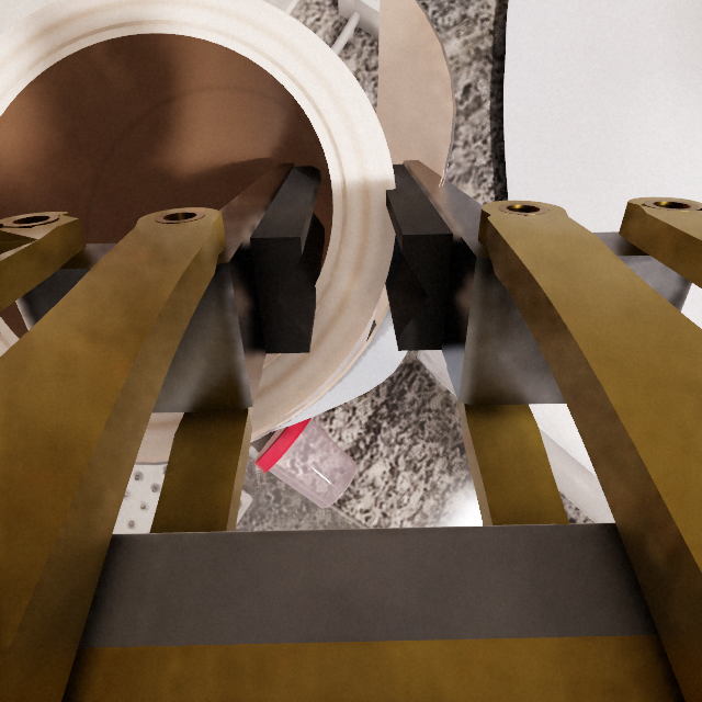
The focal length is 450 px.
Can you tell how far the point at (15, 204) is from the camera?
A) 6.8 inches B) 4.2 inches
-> B
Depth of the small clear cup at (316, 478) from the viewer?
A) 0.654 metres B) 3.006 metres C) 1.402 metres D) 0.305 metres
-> D
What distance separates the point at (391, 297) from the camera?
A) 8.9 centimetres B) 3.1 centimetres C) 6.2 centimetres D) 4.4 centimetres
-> A
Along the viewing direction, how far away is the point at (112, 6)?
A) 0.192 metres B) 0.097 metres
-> B
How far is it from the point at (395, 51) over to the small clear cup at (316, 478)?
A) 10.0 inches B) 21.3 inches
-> A
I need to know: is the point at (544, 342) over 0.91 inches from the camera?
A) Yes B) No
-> A
